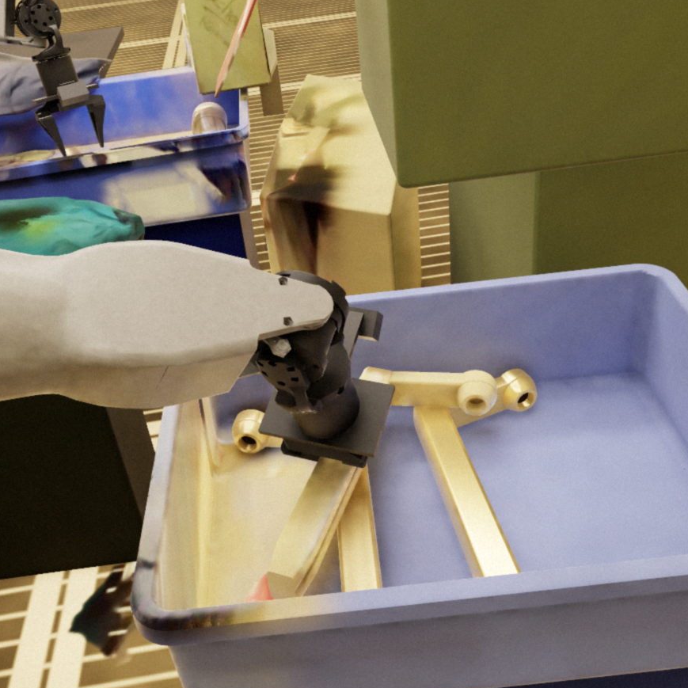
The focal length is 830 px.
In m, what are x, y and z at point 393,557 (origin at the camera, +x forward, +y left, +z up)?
(0.742, -0.043, -0.188)

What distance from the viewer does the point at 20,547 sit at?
116.8cm

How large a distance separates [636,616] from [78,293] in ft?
1.43

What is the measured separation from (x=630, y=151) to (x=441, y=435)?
1.172 feet

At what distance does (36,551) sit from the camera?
3.857ft

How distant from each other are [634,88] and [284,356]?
1.605ft

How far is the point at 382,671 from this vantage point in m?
0.61

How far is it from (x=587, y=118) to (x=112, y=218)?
577 mm

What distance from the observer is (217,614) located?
548 millimetres

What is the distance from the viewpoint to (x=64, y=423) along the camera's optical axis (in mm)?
1043

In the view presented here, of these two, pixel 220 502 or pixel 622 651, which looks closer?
pixel 622 651

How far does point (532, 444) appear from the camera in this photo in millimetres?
841

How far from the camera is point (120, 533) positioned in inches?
46.10

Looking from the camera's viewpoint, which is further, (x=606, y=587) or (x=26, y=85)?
(x=26, y=85)

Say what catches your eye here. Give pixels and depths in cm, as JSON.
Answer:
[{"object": "l-shaped bar", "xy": [364, 552], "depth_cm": 70.4}]

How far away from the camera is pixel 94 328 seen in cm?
50.4

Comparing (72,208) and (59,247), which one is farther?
(72,208)

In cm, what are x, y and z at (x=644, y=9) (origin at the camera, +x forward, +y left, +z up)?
(77.0, -28.5, 31.7)
